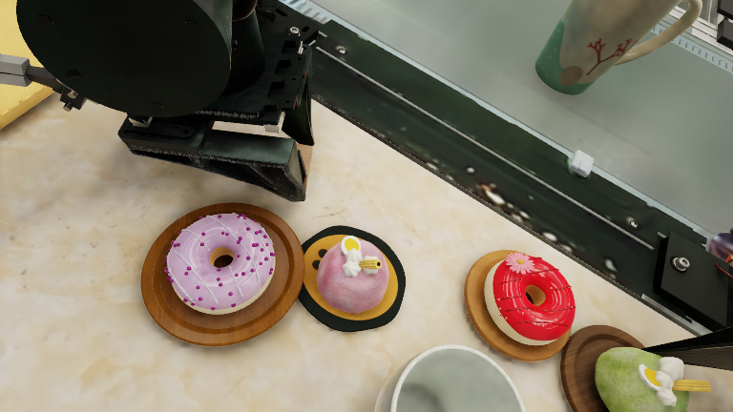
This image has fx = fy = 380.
What's the length of the vector from the large beige mug @ [580, 60] to the purple donut @ [207, 290]? Give it in centimeters.
43.6 cm

I need the actual distance from the red donut @ [511, 289] to the green pastry @ [650, 380], not the on-screen one. Give it in centimeters.
10.1 cm

What's the z-distance of the purple donut @ [207, 290] from the camera? Give it in centimeters.
23.4 cm

